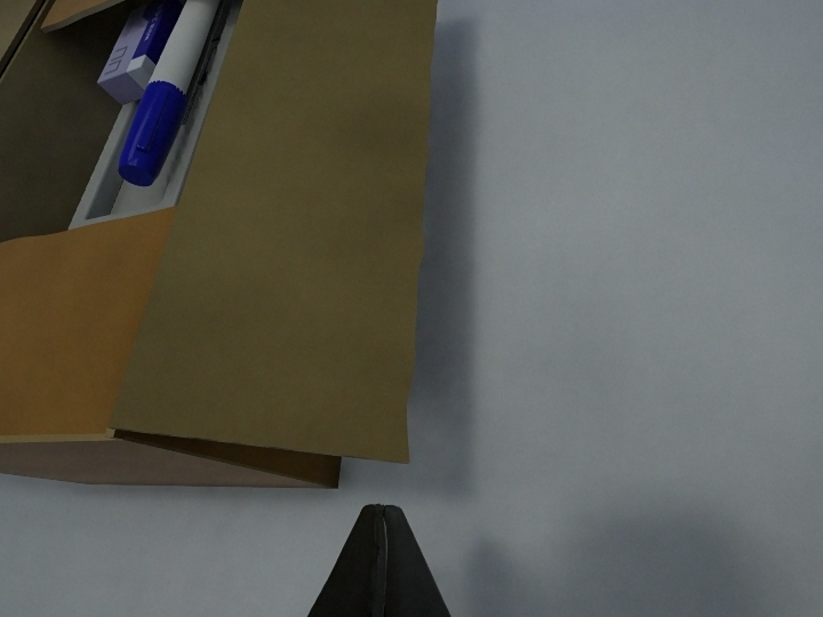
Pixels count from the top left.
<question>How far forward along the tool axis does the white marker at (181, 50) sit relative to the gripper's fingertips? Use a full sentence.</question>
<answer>The axial distance from the jaws to the white marker at (181, 50) is 15.3 cm.</answer>
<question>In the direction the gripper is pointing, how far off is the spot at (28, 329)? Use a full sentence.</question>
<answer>Looking down the gripper's axis, the fingertips are behind the spot at (28, 329) by 5.6 cm.</answer>
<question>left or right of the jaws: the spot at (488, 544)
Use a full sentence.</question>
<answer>Relative to the gripper, the spot at (488, 544) is on the right.</answer>
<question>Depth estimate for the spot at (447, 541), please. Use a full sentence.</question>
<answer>The spot at (447, 541) appears at a camera distance of 17.3 cm.</answer>
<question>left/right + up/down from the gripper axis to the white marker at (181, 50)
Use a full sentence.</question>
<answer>In the tool frame, pointing the fingers straight at the white marker at (181, 50) calls for a shift of 7.9 cm left and 9.9 cm up.</answer>
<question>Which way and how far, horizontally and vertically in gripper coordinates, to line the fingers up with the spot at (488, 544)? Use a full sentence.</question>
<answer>In the gripper's own frame, pointing the fingers straight at the spot at (488, 544) calls for a shift of 3.7 cm right and 6.4 cm down.</answer>
